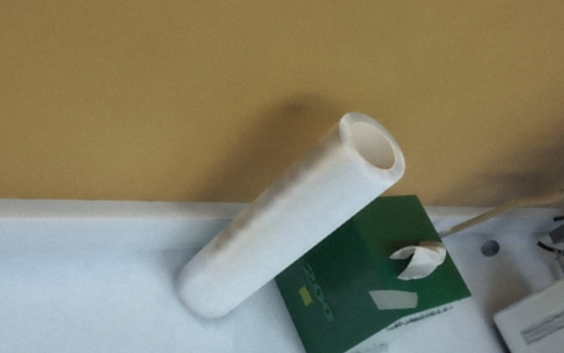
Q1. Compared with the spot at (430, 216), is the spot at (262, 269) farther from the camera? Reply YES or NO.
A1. NO

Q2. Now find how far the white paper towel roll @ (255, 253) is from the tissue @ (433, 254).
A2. approx 15.3cm

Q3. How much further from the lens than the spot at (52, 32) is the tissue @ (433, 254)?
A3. 18.2cm.

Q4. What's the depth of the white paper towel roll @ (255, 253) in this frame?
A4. That's 44.1cm.

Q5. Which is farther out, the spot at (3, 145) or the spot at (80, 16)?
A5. The more distant is the spot at (3, 145).

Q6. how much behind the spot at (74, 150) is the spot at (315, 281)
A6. Close to 14.4cm.

